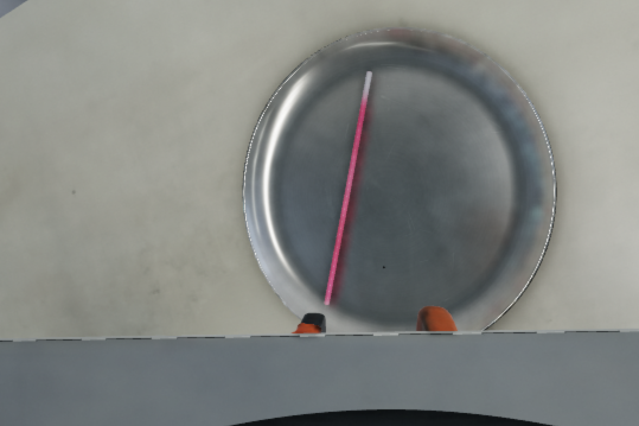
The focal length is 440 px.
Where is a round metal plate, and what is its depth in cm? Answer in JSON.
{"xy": [459, 198], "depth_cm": 34.1}
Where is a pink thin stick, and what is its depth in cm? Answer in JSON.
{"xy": [352, 166], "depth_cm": 36.4}
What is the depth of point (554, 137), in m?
0.320
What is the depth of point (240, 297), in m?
0.414
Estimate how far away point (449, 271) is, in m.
0.345
